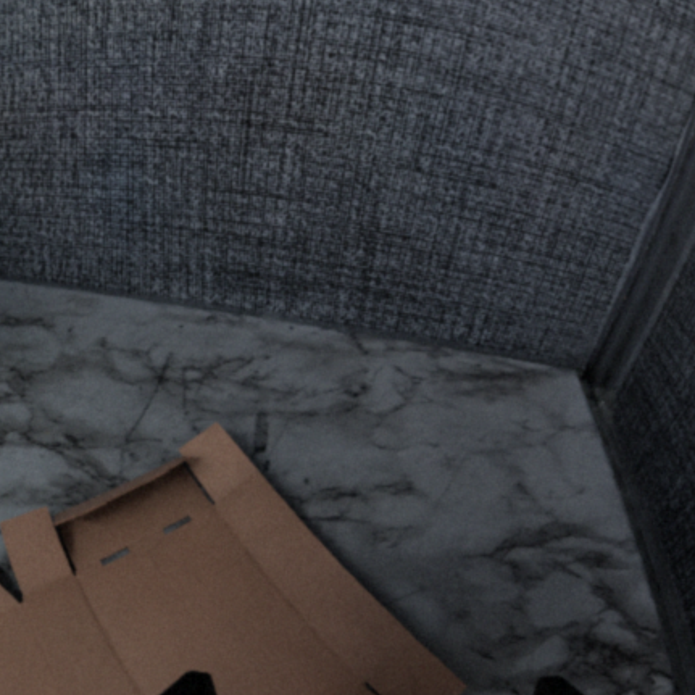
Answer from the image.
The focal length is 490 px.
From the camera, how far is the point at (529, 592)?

26.8 centimeters

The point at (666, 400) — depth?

39.5 centimeters

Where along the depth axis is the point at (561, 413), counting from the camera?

41.3 centimeters

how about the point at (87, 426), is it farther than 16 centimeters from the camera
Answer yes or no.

yes

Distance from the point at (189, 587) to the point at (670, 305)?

47.7 centimeters

